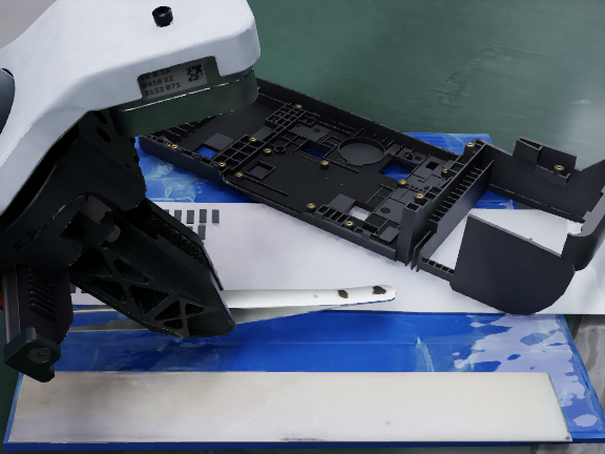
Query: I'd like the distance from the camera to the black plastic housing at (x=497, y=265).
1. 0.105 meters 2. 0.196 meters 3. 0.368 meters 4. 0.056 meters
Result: 3.
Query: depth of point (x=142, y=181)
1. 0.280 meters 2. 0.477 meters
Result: 1.
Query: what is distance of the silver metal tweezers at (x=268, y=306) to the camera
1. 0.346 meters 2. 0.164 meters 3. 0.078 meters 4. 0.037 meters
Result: 1.
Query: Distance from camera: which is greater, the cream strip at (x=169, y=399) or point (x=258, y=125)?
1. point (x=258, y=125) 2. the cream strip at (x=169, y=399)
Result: 1.
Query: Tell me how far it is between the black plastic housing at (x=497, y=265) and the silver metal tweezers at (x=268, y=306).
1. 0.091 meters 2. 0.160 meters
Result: 1.
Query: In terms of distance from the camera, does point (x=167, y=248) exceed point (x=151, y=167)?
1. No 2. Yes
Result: 1.
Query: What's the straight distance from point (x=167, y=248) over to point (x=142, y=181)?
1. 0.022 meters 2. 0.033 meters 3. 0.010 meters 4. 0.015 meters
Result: 2.
